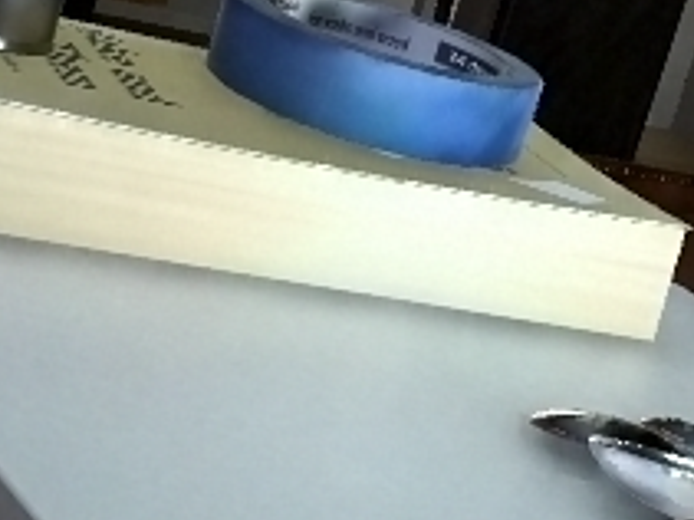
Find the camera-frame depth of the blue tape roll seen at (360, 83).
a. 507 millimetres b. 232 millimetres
a.
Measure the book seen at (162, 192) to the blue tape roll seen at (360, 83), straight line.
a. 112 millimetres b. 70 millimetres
b.
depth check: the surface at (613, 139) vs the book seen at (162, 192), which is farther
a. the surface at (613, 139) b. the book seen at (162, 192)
a.
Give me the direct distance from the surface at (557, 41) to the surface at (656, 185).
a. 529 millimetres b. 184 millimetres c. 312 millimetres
b.
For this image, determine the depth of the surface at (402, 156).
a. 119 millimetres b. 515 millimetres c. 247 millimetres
b.
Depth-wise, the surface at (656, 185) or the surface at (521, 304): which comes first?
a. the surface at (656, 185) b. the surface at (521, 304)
b.
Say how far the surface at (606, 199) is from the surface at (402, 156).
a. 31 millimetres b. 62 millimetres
b.
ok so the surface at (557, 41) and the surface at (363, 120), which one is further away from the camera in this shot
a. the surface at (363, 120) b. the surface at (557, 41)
b.
